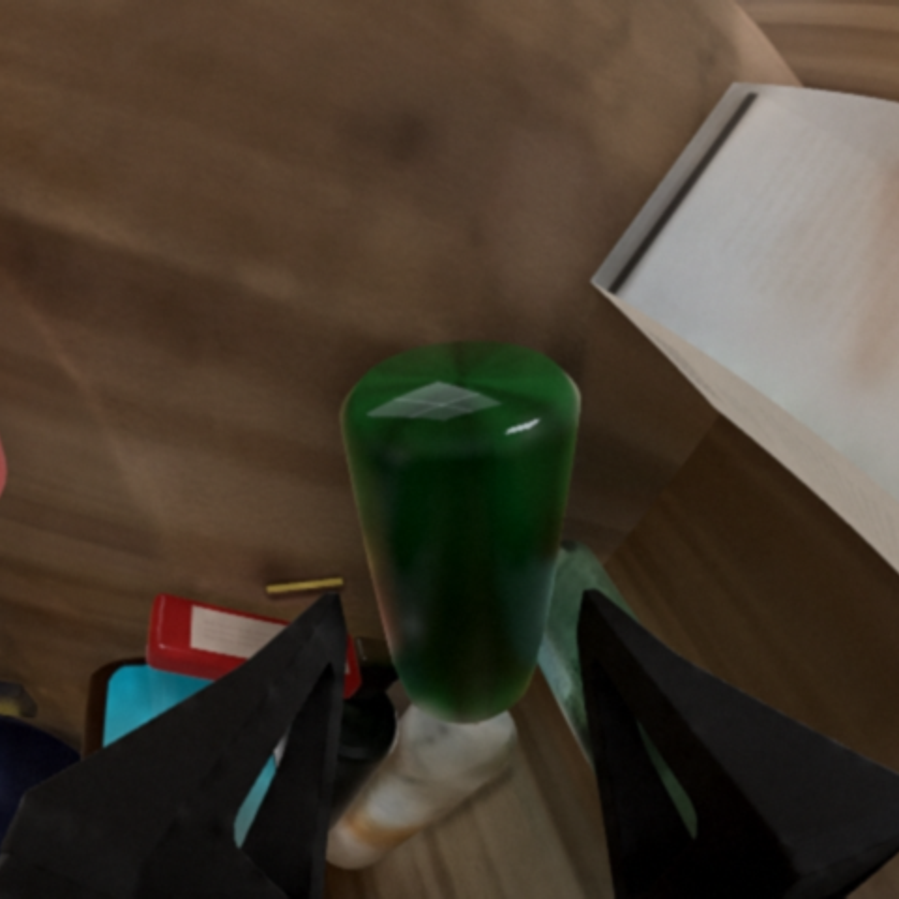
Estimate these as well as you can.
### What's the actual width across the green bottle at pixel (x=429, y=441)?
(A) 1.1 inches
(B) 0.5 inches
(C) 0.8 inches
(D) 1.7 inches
(D) 1.7 inches

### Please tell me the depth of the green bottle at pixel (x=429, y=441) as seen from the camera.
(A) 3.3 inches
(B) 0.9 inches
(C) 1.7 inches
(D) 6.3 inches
(A) 3.3 inches

